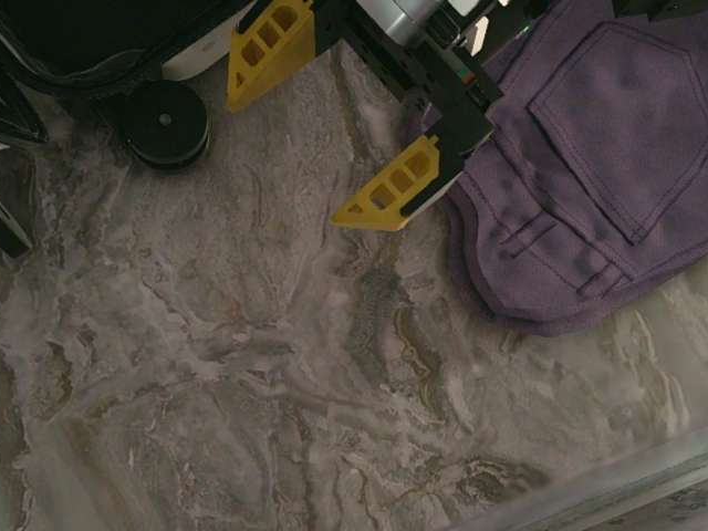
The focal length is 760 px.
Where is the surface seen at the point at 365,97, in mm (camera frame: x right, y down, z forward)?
(9, -127, 579)

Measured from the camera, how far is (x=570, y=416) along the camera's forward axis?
565 millimetres

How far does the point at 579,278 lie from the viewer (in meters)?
0.55

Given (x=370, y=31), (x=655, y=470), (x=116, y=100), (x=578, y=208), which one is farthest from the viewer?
(x=655, y=470)

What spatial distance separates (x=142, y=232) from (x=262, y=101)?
0.435 ft

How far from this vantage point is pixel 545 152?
1.851 ft

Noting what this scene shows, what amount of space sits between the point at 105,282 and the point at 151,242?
43mm

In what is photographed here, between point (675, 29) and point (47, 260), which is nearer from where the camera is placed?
point (47, 260)

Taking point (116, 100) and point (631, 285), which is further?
point (631, 285)

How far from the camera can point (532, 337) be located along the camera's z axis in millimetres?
570

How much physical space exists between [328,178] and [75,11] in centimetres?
21.8

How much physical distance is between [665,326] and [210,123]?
37.5cm

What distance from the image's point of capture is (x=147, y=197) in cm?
55.1

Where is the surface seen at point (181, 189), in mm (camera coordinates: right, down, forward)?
(-126, -55, 555)

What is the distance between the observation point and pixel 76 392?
0.53 m

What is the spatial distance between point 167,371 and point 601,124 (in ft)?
1.19

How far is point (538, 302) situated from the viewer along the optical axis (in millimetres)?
528

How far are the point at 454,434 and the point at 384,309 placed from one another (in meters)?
0.10

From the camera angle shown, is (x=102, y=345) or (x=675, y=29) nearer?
(x=102, y=345)

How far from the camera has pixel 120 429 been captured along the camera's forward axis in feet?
1.74

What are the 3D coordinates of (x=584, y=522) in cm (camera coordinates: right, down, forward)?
(18.2, 20.4, 60.7)

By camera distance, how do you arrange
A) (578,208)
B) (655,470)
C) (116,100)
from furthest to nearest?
(655,470) > (578,208) > (116,100)

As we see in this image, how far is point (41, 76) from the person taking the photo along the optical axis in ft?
1.49
